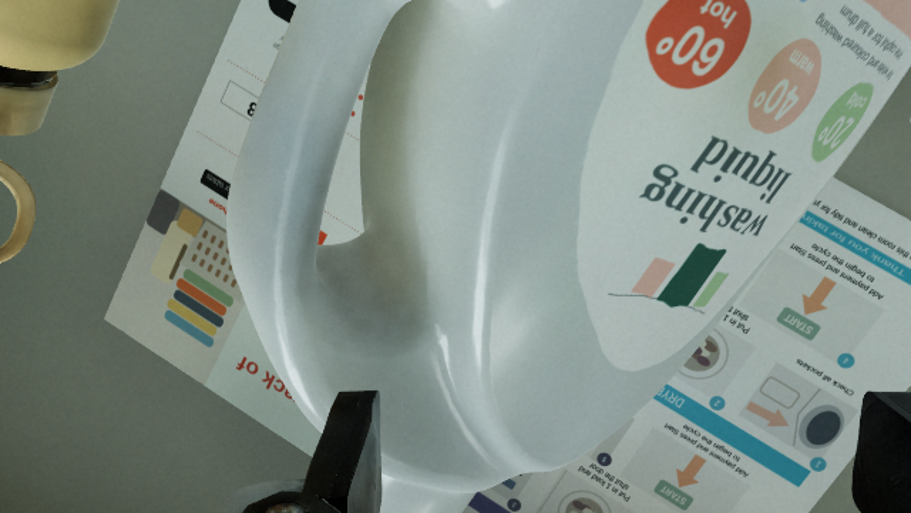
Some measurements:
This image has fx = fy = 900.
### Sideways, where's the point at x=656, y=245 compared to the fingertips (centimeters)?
right by 3 cm

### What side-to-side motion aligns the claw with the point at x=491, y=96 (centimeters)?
left by 2 cm

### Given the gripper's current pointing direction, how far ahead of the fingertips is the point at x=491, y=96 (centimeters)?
7 cm

